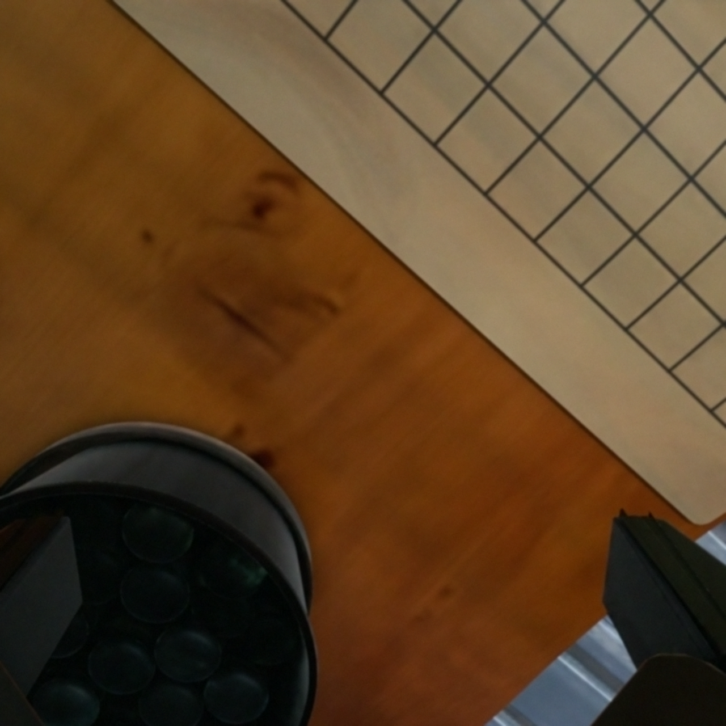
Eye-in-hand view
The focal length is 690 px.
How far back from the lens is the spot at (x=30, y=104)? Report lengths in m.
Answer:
0.217 metres.
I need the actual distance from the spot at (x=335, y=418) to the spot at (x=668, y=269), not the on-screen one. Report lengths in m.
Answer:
0.125 metres.
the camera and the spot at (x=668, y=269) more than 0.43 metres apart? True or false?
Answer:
False.
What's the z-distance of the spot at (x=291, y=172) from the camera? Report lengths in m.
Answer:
0.225 metres.
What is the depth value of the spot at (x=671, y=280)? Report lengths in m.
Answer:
0.229 metres.
